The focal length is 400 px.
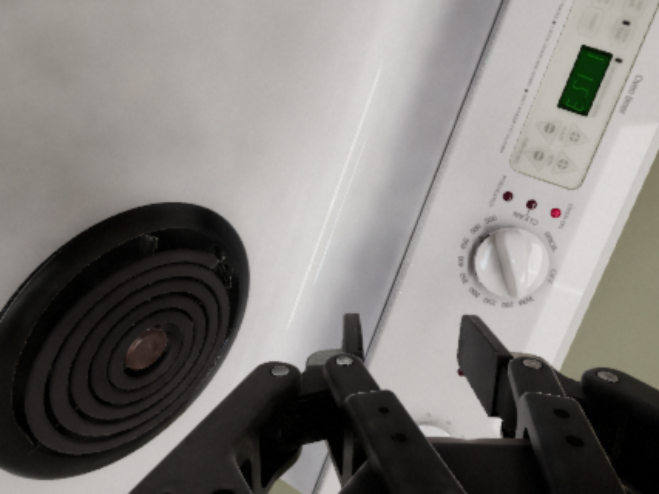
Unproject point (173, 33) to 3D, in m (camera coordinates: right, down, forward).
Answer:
(-0.081, -0.112, 0.210)

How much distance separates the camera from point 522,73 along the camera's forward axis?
0.936 ft

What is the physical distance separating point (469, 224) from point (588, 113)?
4.35 inches

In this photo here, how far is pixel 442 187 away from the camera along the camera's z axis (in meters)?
0.299

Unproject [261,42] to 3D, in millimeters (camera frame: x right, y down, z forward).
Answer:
(-44, -134, 262)

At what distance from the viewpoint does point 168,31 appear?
0.207 meters

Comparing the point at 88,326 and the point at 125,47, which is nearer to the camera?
the point at 125,47

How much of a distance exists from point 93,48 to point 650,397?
0.240 metres

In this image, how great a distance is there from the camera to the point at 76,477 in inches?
10.32

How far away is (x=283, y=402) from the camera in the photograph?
0.104 meters

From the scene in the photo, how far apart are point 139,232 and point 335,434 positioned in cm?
17.2

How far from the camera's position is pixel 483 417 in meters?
0.307

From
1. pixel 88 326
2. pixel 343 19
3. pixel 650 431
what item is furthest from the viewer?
pixel 343 19

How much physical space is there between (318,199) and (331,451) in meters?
0.292

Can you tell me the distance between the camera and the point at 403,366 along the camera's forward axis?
312 millimetres

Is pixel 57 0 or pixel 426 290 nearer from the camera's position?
pixel 57 0

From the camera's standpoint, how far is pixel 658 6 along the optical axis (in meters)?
0.271

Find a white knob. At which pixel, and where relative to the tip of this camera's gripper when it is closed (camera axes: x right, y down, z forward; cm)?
(513,261), offset (9.2, -2.6, 10.5)
